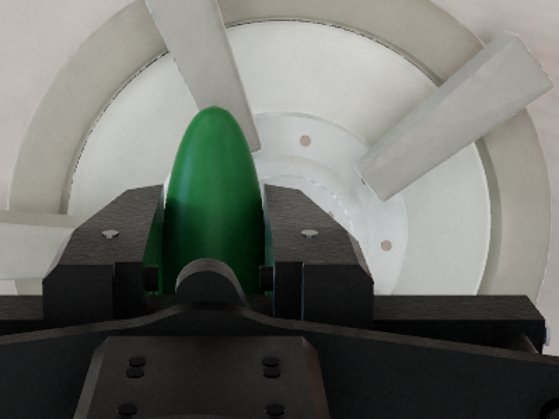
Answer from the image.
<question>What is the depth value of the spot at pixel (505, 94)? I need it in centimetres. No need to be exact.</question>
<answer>about 22 cm</answer>
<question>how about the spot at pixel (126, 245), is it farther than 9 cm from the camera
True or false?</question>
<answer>true</answer>
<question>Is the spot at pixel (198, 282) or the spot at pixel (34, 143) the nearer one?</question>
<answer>the spot at pixel (198, 282)</answer>
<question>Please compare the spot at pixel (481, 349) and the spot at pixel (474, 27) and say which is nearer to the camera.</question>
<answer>the spot at pixel (481, 349)</answer>
